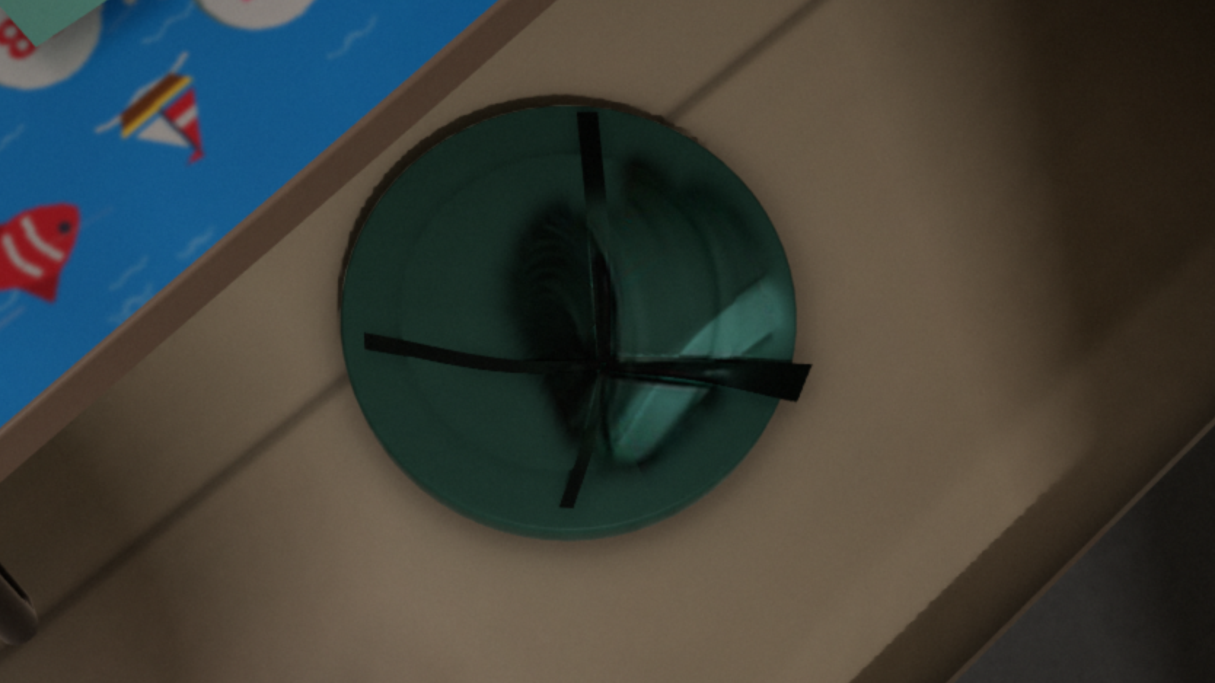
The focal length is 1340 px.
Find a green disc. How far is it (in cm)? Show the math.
Position in the image: (560, 324)
Edge pixels: (354, 394), (785, 250)
Span in the image = √((785 − 354)² + (394 − 250)²) = 454 px
True span ≈ 16.7 cm
Depth = focal length × true span ÷ span in the image = 1340 × 16.7 ÷ 454 = 49.3 cm
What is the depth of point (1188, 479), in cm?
45.7
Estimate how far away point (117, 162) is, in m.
0.200
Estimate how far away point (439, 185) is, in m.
0.504
